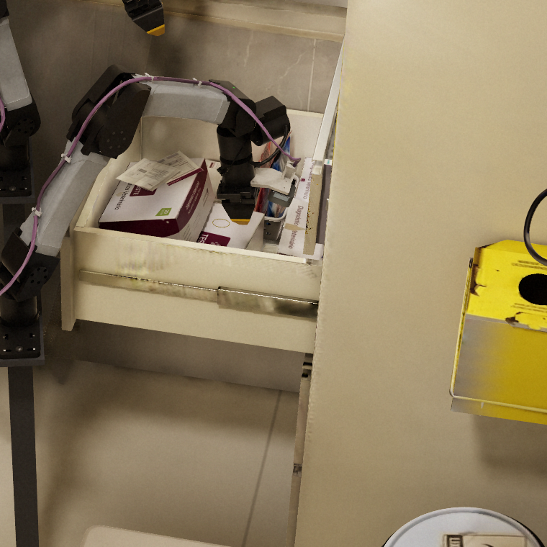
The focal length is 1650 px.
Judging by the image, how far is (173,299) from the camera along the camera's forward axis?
2.944m

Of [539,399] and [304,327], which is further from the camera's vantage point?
[304,327]

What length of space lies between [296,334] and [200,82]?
511 mm

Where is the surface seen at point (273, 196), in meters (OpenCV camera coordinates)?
(0.001, -0.134, 2.863)

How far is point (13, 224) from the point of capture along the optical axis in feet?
10.479

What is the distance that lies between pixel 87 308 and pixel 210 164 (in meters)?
0.480

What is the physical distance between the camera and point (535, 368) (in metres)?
2.631

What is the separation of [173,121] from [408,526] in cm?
93.6

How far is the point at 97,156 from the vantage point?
2639 millimetres

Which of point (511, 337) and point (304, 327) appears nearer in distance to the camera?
point (511, 337)

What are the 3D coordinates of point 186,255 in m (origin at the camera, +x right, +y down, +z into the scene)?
(-0.151, -0.032, 2.880)

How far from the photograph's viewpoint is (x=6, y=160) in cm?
309.2

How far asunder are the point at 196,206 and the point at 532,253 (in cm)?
81.2

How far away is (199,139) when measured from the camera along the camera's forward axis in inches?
130.04

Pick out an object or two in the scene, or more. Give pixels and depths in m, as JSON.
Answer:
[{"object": "white printed paper", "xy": [150, 170], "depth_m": 3.093}]

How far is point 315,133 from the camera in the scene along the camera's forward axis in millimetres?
3251

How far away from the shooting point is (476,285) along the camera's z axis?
8.639 ft

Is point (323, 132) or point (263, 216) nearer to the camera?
point (323, 132)
